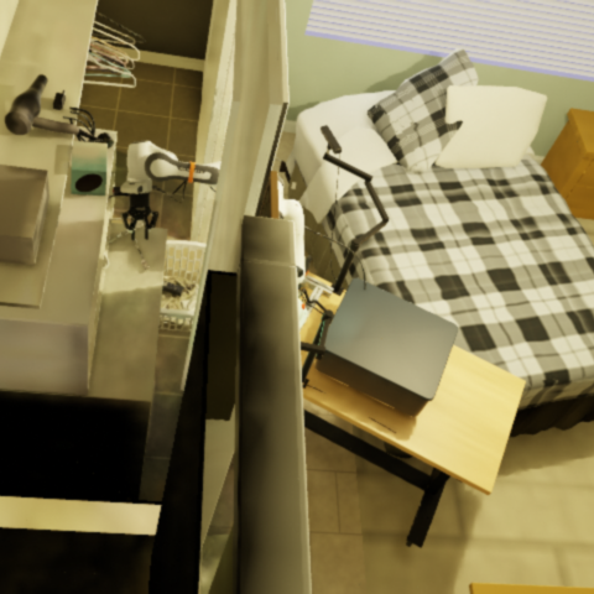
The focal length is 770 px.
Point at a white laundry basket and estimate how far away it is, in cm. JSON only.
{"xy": [203, 245], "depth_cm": 365.4}
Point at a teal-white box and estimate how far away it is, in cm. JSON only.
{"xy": [86, 159], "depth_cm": 239.7}
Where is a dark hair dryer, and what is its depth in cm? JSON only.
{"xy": [17, 121], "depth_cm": 234.4}
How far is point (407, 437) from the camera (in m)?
3.10
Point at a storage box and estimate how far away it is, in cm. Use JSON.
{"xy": [369, 364], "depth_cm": 305.6}
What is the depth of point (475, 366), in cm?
339.1
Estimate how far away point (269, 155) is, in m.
2.36
